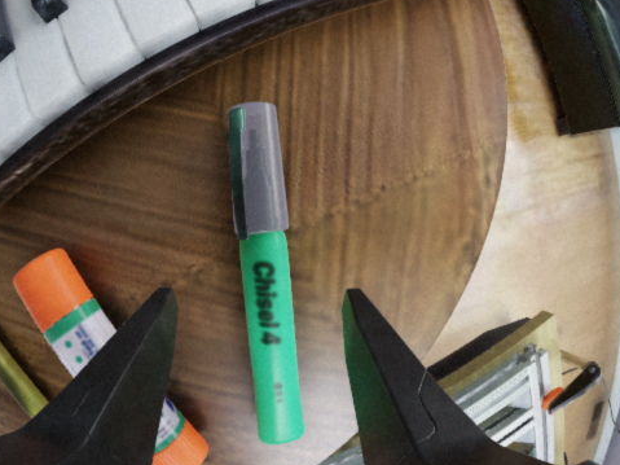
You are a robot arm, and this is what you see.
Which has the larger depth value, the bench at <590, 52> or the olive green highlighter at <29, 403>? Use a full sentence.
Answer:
In this photo, of the bench at <590, 52> and the olive green highlighter at <29, 403>, the more distant one is the bench.
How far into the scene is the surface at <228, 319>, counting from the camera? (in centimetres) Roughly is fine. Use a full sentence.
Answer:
From where the picture was taken, the surface at <228, 319> is about 13cm away.
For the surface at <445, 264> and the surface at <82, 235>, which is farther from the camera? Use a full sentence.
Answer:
Between the surface at <445, 264> and the surface at <82, 235>, the object deeper in the scene is the surface at <445, 264>.
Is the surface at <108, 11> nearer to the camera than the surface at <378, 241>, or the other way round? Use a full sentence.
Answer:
Comparing the surface at <378, 241> and the surface at <108, 11>, the smaller distance from the camera belongs to the surface at <108, 11>.
